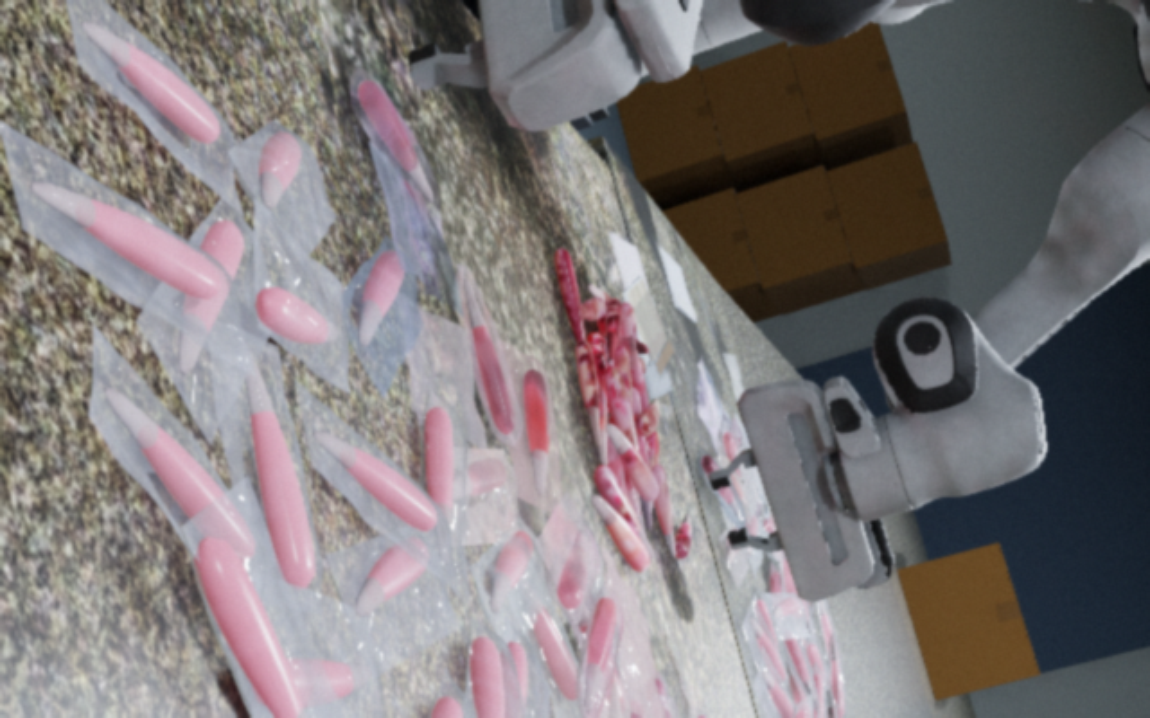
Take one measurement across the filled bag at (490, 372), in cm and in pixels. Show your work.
Physical size ≈ 11.6 cm
Endpoints: (460, 264), (512, 448)
Size in the image = √((512 - 460)² + (448 - 264)²) = 191 px
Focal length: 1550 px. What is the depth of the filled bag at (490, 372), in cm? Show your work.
Distance = focal length × physical size / size in the image = 1550 × 11.6 / 191 = 94.1 cm
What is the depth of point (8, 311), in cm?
49.9
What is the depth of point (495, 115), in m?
1.240
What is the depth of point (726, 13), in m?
1.548
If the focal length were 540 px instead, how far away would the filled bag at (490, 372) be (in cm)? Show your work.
Distance = focal length × physical size / size in the image = 540 × 11.6 / 191 = 32.8 cm
